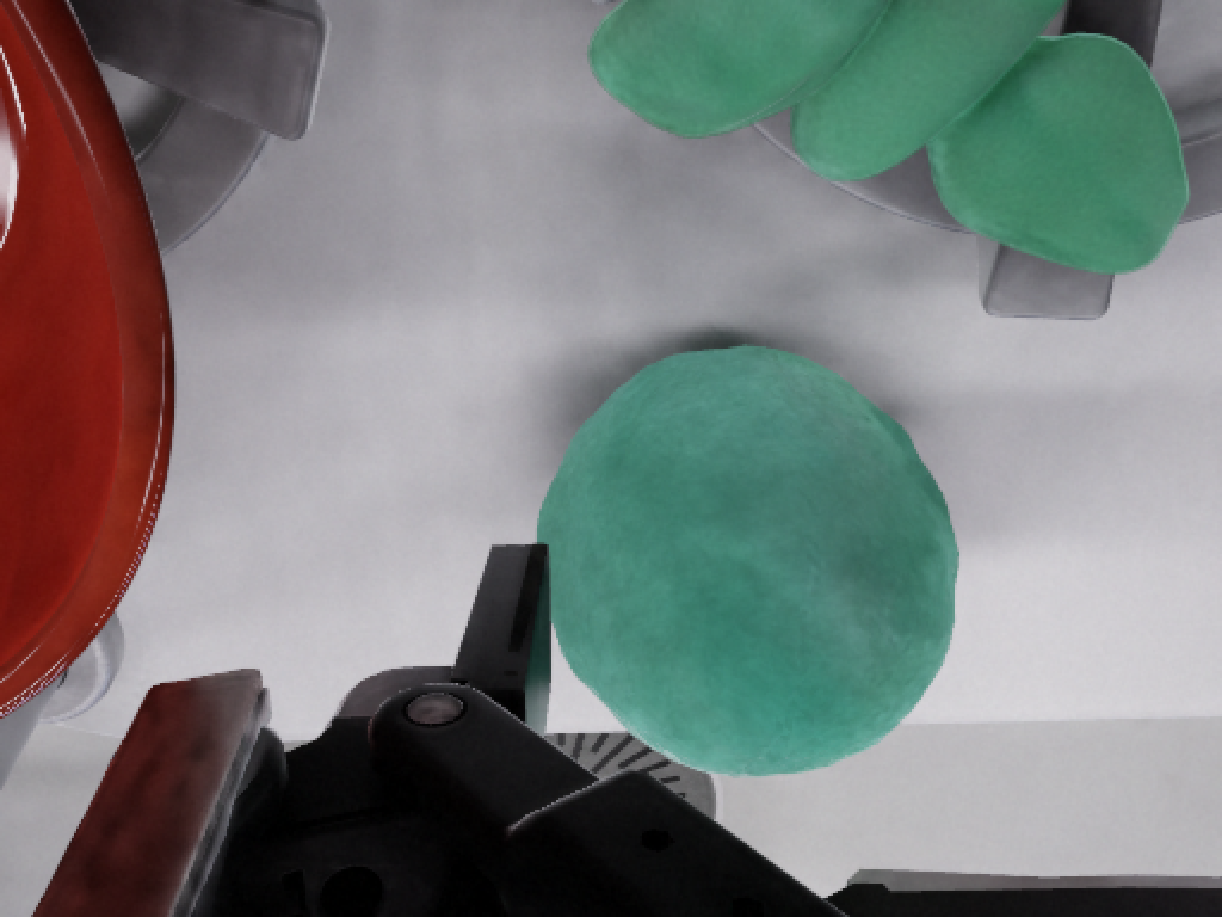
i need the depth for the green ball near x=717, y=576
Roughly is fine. Estimated at 17cm.
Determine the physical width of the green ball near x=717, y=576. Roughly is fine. Just about 6cm.
